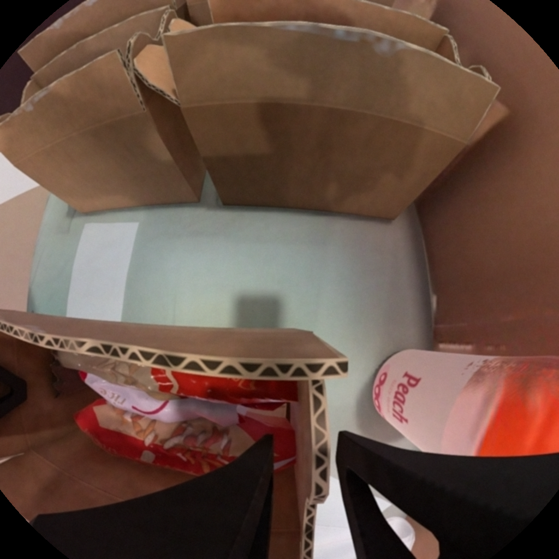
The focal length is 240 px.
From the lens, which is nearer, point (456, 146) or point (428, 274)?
point (456, 146)

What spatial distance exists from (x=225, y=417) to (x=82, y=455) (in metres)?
0.124

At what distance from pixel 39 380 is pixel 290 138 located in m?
0.262

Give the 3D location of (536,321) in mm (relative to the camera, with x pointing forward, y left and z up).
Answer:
(94, -174, -28)

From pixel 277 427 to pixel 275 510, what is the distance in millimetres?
55

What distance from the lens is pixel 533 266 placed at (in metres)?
0.099

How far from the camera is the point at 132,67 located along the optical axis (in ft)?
0.289

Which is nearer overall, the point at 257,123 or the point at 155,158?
the point at 257,123

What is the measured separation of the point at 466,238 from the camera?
17.4 cm

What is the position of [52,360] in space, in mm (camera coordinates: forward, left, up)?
(123, 181, -65)

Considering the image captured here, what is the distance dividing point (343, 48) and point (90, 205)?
32.9 cm

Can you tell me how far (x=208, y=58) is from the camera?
0.287ft

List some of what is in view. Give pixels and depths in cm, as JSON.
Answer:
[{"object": "brown box", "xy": [276, 107], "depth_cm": 12.1}, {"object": "white rectangular strip", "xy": [102, 286], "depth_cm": 23.8}]

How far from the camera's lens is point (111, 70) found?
8.1 centimetres

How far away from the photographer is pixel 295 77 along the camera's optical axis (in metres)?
0.100

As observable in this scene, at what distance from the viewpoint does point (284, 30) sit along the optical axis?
7.3 cm

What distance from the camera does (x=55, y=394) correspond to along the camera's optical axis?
4.56 inches

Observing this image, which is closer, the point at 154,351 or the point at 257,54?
the point at 154,351
